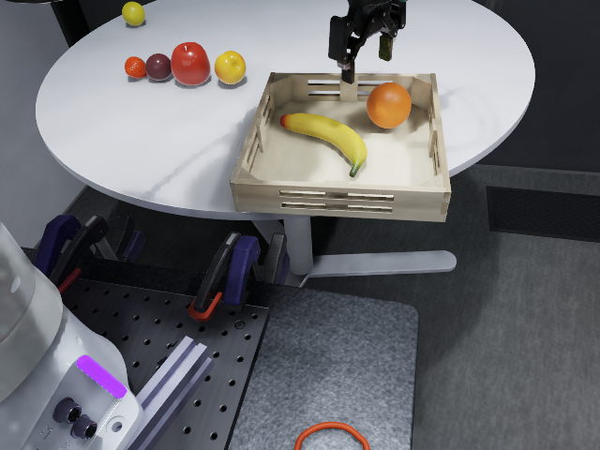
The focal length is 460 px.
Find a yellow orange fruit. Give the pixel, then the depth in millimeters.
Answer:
(226,70), 860 millimeters

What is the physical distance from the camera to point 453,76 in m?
0.871

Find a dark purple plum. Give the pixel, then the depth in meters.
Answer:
[158,62], 0.896 meters

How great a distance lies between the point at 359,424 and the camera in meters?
0.424

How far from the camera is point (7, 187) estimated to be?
1513 millimetres

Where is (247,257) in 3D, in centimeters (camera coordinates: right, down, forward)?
(-5.8, 3.5, 50.7)

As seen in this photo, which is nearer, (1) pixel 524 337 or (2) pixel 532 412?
(2) pixel 532 412

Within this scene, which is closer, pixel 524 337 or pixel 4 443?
pixel 4 443

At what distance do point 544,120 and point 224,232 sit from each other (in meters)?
1.201

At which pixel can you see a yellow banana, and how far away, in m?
(349, 140), 0.684 m

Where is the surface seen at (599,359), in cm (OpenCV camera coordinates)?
(79.9, 35.9, 123.7)

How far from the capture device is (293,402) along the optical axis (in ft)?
1.452

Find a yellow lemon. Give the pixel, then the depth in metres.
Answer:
[137, 14], 1.108 metres

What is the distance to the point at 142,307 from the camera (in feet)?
1.696

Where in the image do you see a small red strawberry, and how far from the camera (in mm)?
(135, 69), 917 mm

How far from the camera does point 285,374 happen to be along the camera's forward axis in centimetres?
46.3

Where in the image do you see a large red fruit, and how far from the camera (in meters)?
(191, 67), 0.870 meters

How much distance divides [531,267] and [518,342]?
29.0 centimetres

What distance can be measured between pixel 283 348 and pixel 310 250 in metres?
0.942

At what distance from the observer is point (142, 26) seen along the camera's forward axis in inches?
44.74

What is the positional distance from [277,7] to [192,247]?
2.739 feet

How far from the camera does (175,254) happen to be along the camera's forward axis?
160.2 centimetres
